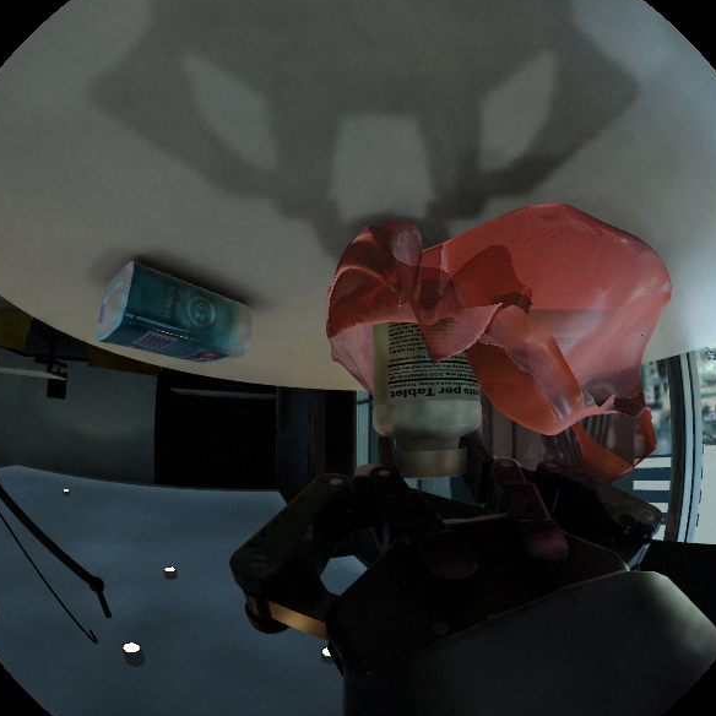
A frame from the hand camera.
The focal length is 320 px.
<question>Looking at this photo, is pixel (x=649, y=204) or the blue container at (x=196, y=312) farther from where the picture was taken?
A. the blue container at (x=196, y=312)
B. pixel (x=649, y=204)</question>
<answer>A</answer>
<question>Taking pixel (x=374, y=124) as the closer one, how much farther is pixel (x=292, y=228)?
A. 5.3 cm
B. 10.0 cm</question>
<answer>A</answer>
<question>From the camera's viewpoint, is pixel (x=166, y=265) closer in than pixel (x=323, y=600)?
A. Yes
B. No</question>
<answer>B</answer>
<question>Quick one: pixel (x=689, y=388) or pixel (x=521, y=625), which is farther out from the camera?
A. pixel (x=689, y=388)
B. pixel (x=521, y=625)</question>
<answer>A</answer>
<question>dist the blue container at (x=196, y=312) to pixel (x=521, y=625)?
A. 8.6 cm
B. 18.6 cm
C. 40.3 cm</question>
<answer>B</answer>
